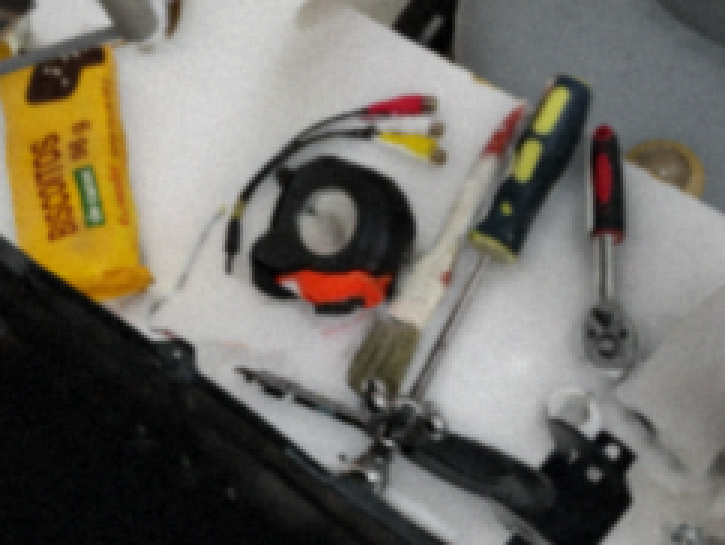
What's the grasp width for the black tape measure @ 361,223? around 78 millimeters
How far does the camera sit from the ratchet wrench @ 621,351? around 770 millimeters
